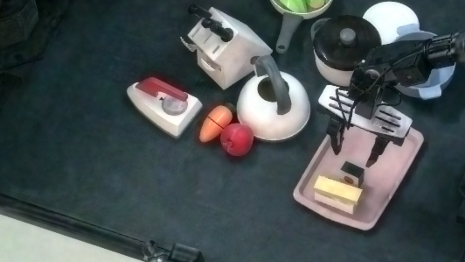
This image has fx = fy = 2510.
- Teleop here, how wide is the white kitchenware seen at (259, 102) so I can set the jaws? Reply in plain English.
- Somewhere near 0.12 m.
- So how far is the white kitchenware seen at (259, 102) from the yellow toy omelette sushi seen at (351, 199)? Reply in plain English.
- I'd say 0.23 m.
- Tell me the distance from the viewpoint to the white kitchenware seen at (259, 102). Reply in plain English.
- Roughly 4.13 m.
